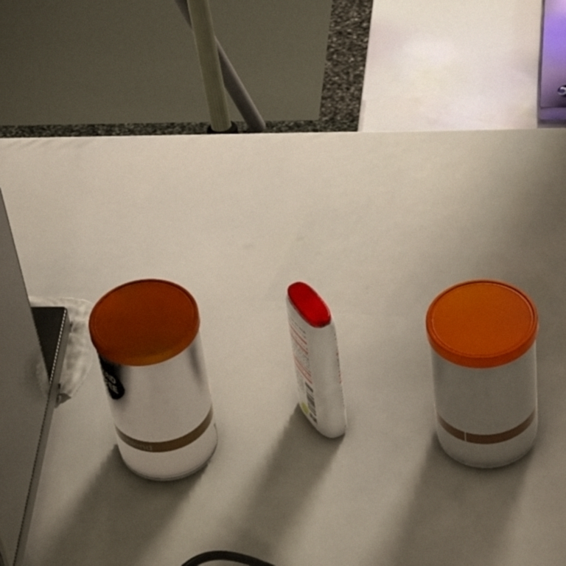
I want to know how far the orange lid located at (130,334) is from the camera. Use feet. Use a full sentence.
The depth at the orange lid located at (130,334) is 4.8 feet.
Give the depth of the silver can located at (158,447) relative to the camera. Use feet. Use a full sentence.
The depth at the silver can located at (158,447) is 5.0 feet.
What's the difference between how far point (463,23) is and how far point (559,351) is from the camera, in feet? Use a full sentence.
Subtracting the depth of point (559,351) from that of point (463,23) gives 1.9 feet.
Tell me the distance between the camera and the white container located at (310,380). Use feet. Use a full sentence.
The white container located at (310,380) lies at roughly 5.0 feet from the camera.
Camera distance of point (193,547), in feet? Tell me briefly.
The camera sees point (193,547) at a depth of 4.9 feet.
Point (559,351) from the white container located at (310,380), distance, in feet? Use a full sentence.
In the real scene, point (559,351) and the white container located at (310,380) are separated by 0.7 feet, point to point.
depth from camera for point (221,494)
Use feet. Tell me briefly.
Point (221,494) has a depth from the camera of 5.0 feet.
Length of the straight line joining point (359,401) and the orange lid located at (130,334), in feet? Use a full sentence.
The distance separating point (359,401) and the orange lid located at (130,334) is roughly 0.7 feet.
